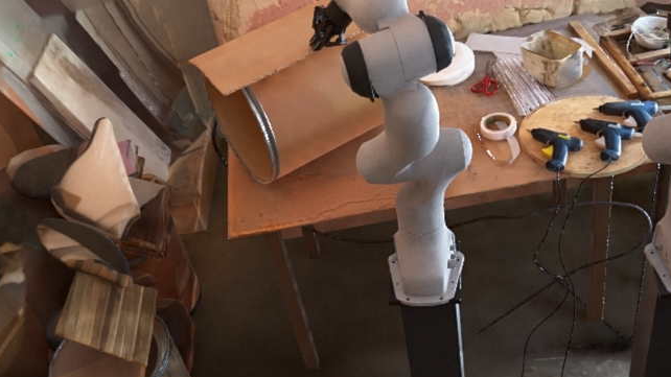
Looking at the picture, what's the actual width of the brown slatted panel seen at column 129, row 330? Report lengths in meters. A rough figure will do. Leave out the unit.
0.3
Between the brown slatted panel seen at column 129, row 330 and the pale beige scrap seen at column 79, row 188, what's the distance? Report lengths in meters. A rough figure will do. Leave out the unit.
0.6
